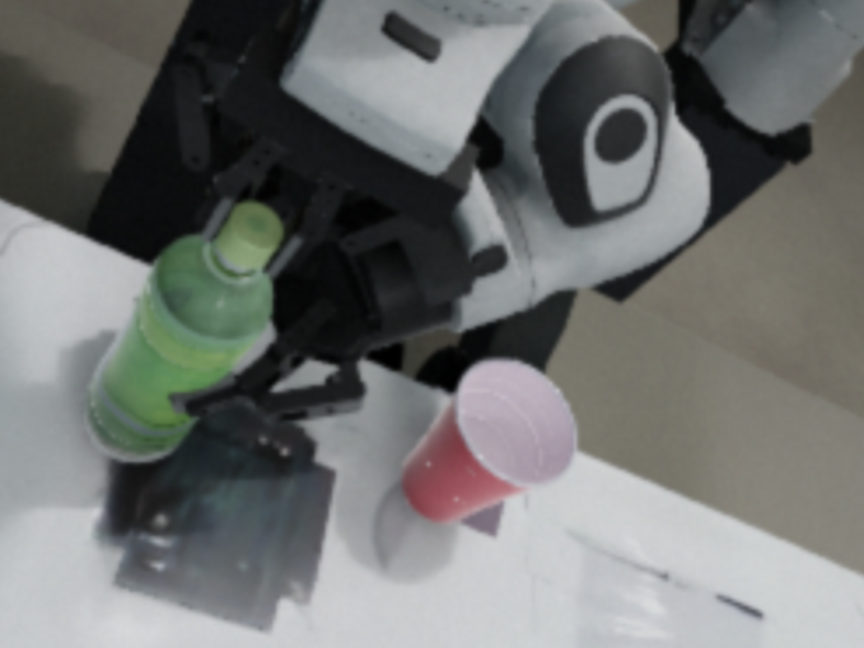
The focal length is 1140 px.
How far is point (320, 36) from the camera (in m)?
0.372
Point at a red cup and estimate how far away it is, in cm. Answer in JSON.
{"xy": [466, 471], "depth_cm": 73.1}
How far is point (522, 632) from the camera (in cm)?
80.4
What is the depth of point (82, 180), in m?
1.707
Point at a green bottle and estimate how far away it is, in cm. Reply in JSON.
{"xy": [152, 359], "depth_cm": 61.1}
